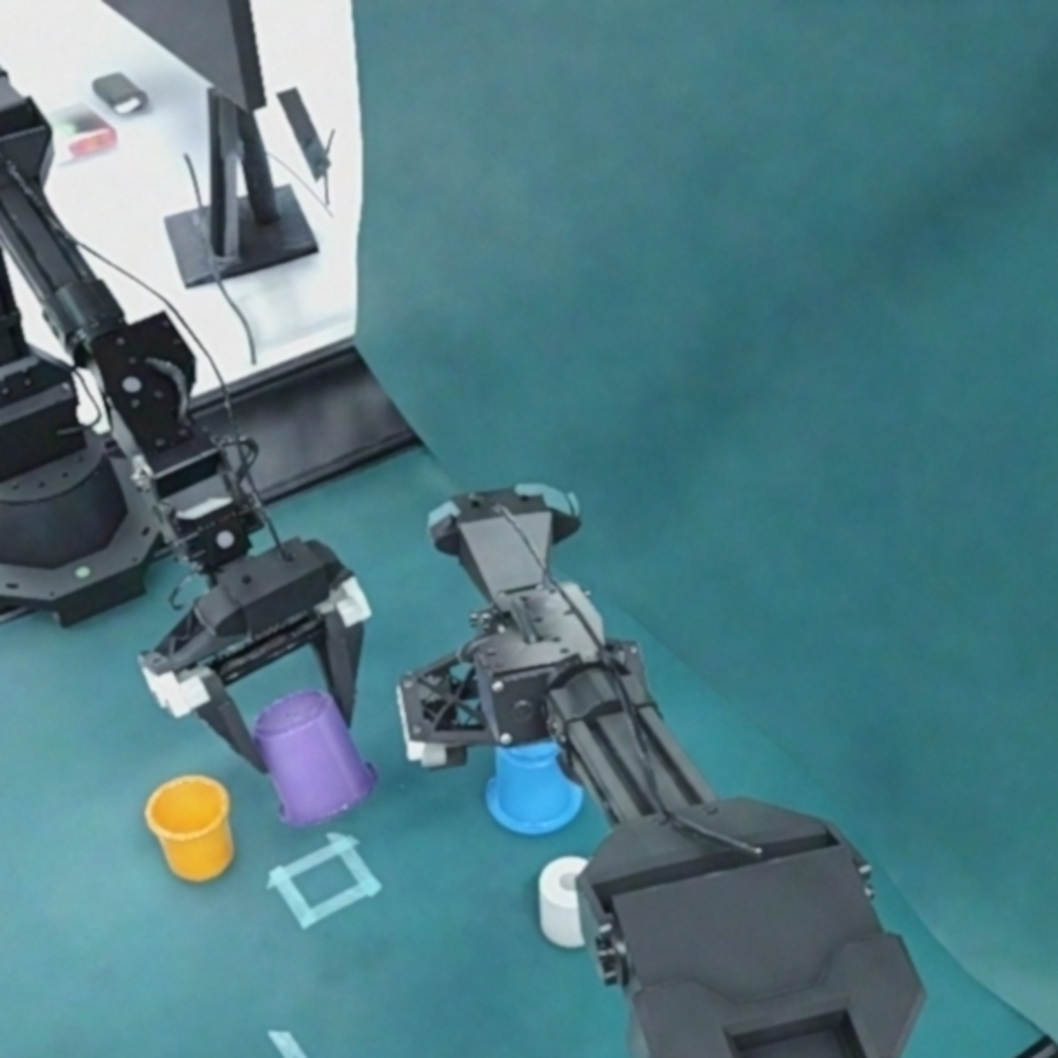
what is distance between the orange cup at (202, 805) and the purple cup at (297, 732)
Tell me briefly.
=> They're about 182 millimeters apart.
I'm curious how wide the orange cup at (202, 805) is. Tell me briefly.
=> It's about 57 millimeters across.
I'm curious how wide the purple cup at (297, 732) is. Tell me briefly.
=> Around 61 millimeters, I'd say.
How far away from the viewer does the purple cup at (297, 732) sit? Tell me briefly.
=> The depth is 1028 millimeters.
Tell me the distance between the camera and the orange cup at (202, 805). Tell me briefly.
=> I'd estimate 1173 millimeters.
